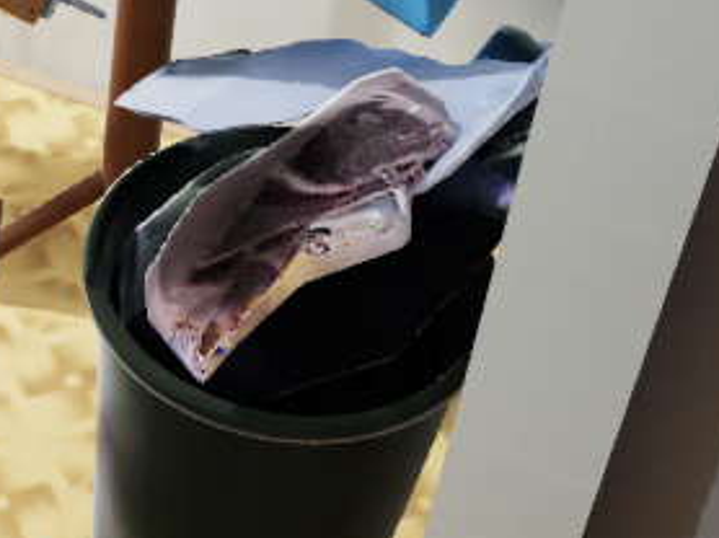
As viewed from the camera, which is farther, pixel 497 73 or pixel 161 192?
pixel 161 192

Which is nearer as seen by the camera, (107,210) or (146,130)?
(107,210)

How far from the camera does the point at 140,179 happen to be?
1.812m

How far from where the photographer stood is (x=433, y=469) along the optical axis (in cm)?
234.4

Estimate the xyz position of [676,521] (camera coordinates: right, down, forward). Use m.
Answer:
(0.258, 0.205, 1.525)

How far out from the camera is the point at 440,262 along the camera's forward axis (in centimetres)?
165.9

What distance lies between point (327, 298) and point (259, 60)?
0.269 meters

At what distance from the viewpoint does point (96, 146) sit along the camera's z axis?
265.7 centimetres

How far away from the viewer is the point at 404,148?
1.586m

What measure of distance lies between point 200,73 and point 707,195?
63.9 cm

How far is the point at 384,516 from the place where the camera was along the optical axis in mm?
1837

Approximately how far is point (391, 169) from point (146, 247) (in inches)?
11.81

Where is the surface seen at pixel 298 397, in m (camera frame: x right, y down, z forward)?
(-0.056, 0.118, 1.739)

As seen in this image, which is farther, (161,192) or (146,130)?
(146,130)

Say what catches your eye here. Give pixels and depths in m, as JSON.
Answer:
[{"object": "dusky pink garment", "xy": [324, 192], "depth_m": 1.571}, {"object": "light blue cloth", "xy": [166, 96], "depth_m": 1.753}]

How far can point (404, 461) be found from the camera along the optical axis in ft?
5.804

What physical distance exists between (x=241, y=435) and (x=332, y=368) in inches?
3.89

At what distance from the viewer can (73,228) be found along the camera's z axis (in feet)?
8.321
